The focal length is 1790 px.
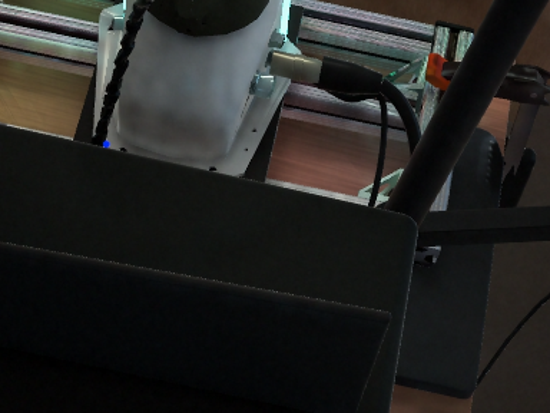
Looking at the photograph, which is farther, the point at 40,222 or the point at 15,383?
the point at 40,222

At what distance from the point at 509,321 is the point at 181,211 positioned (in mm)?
1164

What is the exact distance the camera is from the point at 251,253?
52.76 inches

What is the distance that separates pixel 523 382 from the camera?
2395 mm

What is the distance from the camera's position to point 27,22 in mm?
1654

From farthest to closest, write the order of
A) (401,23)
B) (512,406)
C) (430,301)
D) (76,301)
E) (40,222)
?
(512,406) → (401,23) → (430,301) → (40,222) → (76,301)

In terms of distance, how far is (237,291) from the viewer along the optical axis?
1116mm

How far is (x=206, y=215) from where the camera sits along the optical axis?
1353 mm

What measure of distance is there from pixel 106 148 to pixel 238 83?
19.1 centimetres

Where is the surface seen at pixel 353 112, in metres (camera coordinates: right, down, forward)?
(0.071, -0.086, 1.643)

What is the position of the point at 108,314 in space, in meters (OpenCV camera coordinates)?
(-0.109, 0.071, 1.173)

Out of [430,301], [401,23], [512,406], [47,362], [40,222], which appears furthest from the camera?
[512,406]

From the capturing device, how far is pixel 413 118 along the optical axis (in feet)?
5.146

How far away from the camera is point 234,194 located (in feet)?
4.480

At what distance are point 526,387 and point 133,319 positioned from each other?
51.29 inches

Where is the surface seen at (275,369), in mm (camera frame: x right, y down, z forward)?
(0, 108, 1198)

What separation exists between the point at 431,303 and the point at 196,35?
0.310m

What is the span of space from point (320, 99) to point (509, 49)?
17.86 inches

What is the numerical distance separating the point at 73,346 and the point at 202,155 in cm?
36.8

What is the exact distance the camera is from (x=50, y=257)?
112.2cm

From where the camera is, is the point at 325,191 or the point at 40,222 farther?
the point at 325,191

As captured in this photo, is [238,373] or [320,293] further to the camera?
[320,293]

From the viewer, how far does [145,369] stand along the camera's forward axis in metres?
1.236
